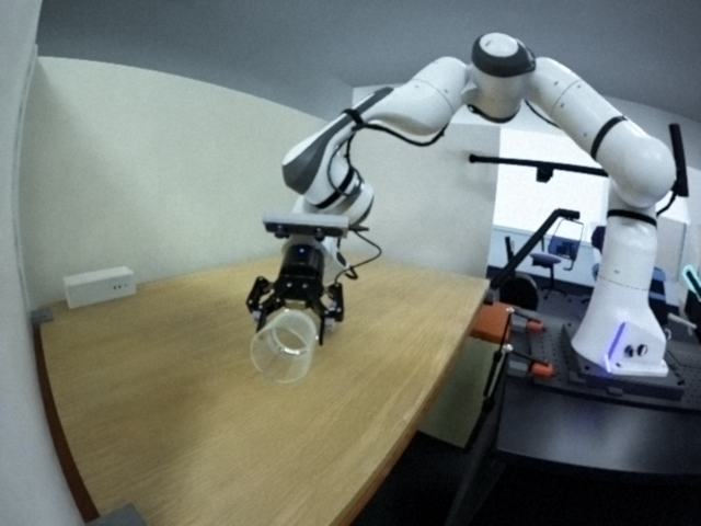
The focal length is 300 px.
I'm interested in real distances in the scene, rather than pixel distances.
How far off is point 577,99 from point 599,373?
1.518ft

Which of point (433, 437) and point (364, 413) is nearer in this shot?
point (364, 413)

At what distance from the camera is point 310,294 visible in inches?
17.89

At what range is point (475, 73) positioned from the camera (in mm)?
447

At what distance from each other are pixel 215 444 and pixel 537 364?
0.479 meters

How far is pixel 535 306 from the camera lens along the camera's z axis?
149.0 centimetres

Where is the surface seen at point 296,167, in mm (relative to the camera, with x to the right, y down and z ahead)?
(-87, -153, 462)

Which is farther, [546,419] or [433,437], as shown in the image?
[433,437]

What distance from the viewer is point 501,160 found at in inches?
33.33

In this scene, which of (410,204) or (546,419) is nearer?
(546,419)

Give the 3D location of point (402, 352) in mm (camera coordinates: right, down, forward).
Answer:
(88, 151, 491)

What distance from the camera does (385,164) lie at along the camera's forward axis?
1.252m

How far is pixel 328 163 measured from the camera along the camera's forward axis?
474mm

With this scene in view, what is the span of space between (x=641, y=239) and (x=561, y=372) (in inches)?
10.49

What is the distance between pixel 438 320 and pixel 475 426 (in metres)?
0.245

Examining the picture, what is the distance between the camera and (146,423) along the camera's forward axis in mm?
250

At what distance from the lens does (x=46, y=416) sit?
231 millimetres
